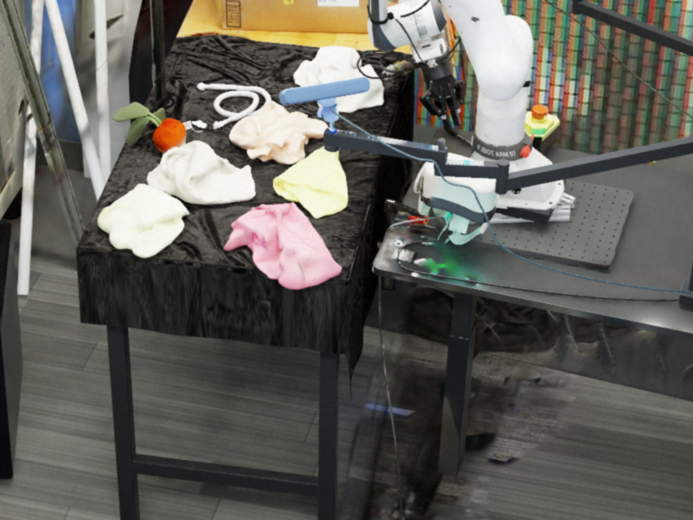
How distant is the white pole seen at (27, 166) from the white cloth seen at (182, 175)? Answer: 130 centimetres.
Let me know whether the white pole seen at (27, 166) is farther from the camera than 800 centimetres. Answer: No.
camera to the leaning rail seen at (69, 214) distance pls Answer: 545 centimetres.
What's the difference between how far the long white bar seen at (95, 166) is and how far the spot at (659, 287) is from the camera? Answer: 115 centimetres.
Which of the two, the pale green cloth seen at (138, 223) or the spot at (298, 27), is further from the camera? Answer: The spot at (298, 27).
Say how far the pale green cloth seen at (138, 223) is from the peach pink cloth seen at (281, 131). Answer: 45 centimetres.
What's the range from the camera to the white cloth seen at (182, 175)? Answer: 430 centimetres.
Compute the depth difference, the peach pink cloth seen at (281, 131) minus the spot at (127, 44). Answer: -118 centimetres.
